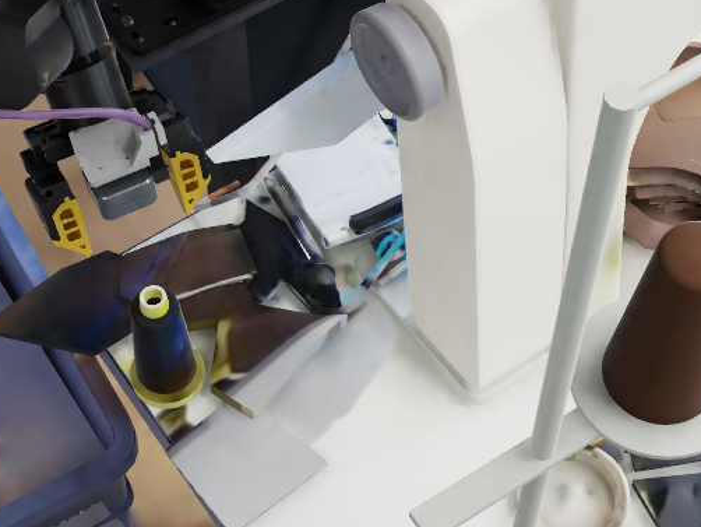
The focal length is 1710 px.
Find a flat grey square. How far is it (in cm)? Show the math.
Location: (240, 478)
Edge pixels: (199, 495), (284, 426)
Size in the image = √((284 - 199)² + (495 - 426)²) = 109 px
True size ≈ 8.7 cm
Depth = focal length · true size / size in the image = 1710 · 8.7 / 109 = 136.5 cm
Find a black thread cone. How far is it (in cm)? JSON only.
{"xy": [157, 371], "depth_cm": 133.3}
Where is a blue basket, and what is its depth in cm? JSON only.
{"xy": [83, 385], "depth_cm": 159.2}
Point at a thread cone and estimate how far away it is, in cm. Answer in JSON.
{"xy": [682, 270], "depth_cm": 82.3}
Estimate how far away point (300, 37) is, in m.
2.494
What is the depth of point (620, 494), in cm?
132.0
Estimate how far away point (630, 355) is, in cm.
89.1
